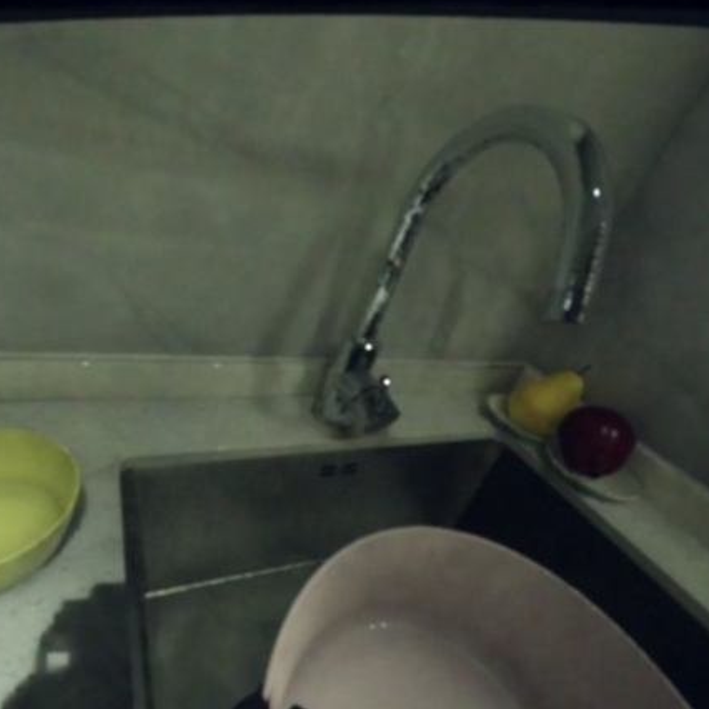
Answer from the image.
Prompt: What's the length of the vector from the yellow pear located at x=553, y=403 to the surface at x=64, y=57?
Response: ~61.9 centimeters

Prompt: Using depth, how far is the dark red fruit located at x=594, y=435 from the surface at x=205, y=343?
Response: ~45.9 centimeters

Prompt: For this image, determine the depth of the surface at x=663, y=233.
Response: ~60.4 centimeters

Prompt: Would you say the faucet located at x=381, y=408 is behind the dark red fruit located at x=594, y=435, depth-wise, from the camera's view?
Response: no

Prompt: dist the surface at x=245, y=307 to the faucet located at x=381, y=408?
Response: ~17.6 centimeters

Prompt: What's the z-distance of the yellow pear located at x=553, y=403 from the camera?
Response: ~60.2 centimeters

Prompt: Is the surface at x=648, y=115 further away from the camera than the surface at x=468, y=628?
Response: yes

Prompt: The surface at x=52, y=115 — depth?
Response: ~27.0 centimeters

